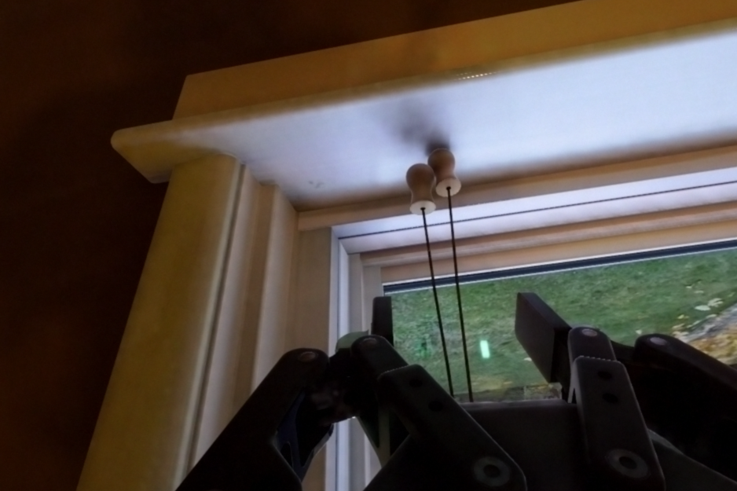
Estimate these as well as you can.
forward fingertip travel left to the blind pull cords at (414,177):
89 mm
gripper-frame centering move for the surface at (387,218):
26 mm left, then 16 mm up
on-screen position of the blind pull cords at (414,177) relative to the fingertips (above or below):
above
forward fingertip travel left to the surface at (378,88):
82 mm
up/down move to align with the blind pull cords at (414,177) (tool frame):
51 mm up
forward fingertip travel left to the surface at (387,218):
131 mm
